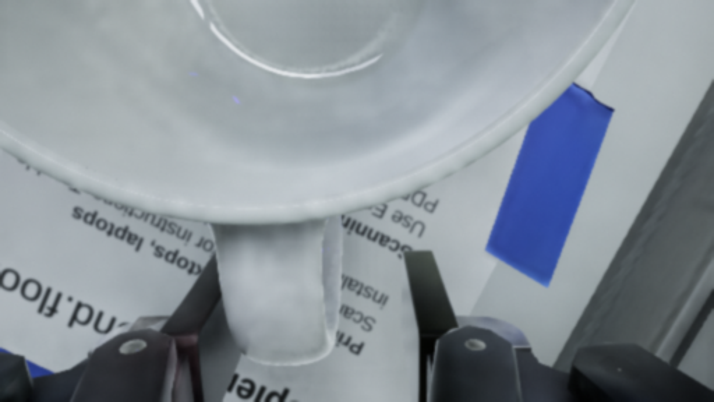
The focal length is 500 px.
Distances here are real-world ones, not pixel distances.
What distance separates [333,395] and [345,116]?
3.67 inches

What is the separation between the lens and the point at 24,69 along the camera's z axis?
87 millimetres

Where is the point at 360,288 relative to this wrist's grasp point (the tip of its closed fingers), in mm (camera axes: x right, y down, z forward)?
(9, 7, 41)

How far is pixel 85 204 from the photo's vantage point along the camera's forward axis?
160 millimetres

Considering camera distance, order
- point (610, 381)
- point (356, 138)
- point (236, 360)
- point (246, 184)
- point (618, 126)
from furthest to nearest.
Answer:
point (618, 126)
point (356, 138)
point (236, 360)
point (246, 184)
point (610, 381)

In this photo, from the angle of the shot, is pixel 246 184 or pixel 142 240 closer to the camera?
pixel 246 184

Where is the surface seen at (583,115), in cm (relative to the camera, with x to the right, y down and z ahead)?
(7.0, -2.7, 15.7)

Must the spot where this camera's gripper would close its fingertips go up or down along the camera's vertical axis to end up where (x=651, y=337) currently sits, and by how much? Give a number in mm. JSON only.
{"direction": "down", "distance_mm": 20}

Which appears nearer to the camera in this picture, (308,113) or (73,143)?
(73,143)

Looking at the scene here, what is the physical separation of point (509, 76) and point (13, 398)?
9.0cm

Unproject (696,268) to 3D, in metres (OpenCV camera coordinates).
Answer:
(0.102, 0.020, 0.152)

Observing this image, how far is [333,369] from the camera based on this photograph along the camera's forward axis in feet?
0.549

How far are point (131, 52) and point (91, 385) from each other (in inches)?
3.58

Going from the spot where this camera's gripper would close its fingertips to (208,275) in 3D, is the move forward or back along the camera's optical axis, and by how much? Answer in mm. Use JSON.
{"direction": "back", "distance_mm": 18}

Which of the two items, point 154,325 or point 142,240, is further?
point 142,240

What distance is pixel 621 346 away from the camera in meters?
0.074

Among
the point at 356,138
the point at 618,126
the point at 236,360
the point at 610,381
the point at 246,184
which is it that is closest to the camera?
the point at 610,381

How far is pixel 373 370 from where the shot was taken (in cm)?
16.8

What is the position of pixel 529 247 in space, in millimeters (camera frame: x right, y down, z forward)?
(55, 15, 162)

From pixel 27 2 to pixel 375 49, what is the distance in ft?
0.276

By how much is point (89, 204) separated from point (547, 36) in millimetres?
142

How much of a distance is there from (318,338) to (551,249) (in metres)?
0.101

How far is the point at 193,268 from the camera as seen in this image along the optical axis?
16.3 centimetres

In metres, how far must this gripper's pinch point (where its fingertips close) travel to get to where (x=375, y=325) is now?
0.049

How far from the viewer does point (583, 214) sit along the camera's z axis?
16.1 centimetres

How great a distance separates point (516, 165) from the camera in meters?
0.159

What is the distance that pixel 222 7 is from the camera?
0.475 ft
